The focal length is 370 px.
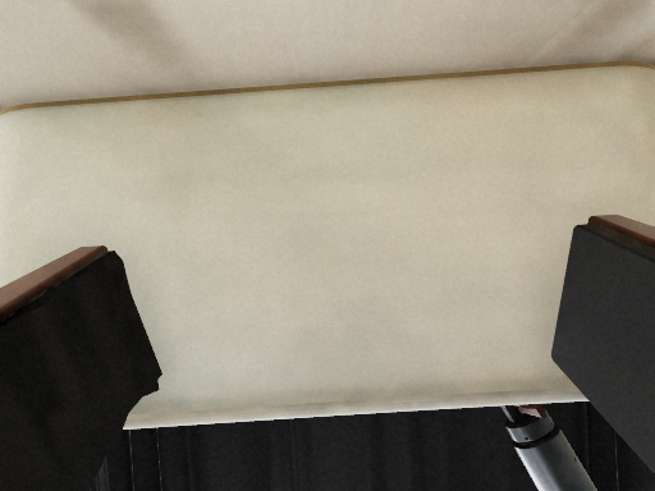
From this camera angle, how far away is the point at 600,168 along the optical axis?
3.37 inches

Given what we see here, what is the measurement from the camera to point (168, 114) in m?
0.087

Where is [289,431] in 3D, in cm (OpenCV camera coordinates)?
(-14.8, 73.1, 144.6)

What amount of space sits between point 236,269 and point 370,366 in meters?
0.039

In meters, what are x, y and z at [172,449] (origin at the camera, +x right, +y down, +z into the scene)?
(-0.618, 0.812, 1.465)

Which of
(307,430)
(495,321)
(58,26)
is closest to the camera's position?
(58,26)

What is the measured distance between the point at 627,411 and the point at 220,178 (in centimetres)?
8.4

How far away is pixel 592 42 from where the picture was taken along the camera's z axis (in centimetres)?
7.7

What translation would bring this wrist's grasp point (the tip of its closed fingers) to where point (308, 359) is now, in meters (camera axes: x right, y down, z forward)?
(-0.008, 0.016, 0.024)

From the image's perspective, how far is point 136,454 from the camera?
4.954 feet

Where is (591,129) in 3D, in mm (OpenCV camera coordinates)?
(62, -27, 86)

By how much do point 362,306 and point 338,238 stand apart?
0.017 m

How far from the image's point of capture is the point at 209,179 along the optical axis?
0.087 metres

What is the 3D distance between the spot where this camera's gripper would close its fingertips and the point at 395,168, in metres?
0.039

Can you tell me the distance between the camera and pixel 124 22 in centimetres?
5.9

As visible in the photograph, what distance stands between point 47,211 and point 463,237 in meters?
0.098

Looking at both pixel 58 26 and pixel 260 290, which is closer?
pixel 58 26

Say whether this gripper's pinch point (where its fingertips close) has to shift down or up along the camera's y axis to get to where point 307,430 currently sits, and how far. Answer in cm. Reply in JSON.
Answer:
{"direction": "down", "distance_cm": 70.5}

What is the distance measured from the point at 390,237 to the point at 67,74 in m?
0.077

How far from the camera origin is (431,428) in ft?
4.510

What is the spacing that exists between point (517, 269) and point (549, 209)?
0.016 metres

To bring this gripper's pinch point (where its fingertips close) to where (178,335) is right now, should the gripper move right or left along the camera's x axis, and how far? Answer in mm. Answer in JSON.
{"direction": "left", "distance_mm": 38}

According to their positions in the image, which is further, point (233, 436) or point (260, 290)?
point (233, 436)

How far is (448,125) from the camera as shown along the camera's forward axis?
0.283 ft

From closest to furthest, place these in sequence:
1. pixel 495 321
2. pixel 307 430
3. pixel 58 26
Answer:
1. pixel 58 26
2. pixel 495 321
3. pixel 307 430

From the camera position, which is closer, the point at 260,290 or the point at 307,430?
the point at 260,290

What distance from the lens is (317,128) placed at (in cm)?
8.7
